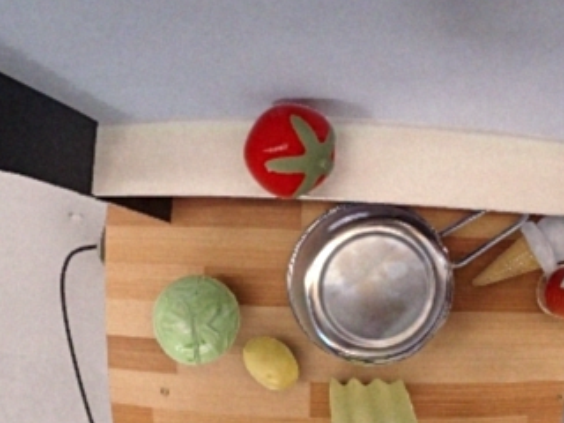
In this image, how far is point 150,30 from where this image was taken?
13.8cm

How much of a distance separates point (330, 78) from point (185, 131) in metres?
0.093

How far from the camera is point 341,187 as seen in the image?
234mm

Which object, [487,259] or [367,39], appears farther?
[487,259]

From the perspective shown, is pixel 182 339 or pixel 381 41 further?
pixel 182 339

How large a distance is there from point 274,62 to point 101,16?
6.3cm

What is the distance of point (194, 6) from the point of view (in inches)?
4.84

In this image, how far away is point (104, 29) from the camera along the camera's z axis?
13.5 centimetres

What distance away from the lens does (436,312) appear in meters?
0.303

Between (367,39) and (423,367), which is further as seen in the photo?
(423,367)

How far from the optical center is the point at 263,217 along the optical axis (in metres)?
0.371

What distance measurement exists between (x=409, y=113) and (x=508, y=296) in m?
0.209

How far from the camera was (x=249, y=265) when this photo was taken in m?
0.370

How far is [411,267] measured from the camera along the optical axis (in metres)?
0.307

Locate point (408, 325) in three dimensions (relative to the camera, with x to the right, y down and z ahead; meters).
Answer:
(0.083, 0.075, 0.305)

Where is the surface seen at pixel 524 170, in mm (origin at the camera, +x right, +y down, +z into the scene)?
(123, -24, 225)
